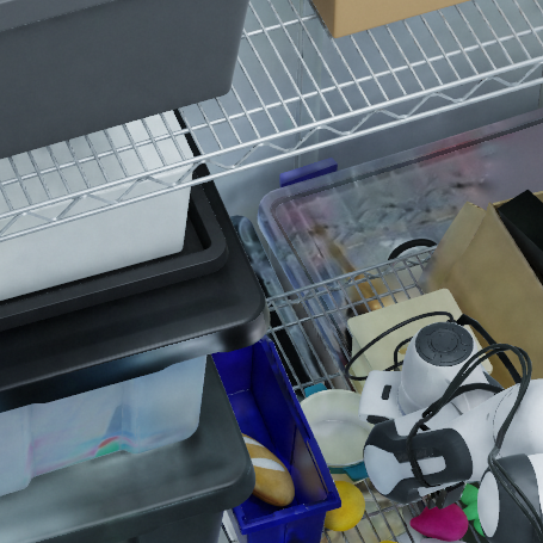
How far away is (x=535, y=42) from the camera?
15.853 feet

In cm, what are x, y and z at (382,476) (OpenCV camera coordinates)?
(12.9, 23.8, 337.6)

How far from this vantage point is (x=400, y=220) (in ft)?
15.15

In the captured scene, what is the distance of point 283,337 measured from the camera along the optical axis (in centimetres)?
450.8

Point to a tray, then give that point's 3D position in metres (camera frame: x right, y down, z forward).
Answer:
(198, 253), at (-0.082, -0.020, 3.301)

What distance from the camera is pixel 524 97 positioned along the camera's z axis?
16.183 feet

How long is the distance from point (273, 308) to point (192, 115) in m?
0.63

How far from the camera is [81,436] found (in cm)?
343.4

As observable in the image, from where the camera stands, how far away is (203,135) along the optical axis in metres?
4.65

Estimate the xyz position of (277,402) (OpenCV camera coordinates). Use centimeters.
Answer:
(0.8, 17.1, 380.9)

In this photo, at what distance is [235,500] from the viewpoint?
3504mm

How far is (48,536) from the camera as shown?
3436mm
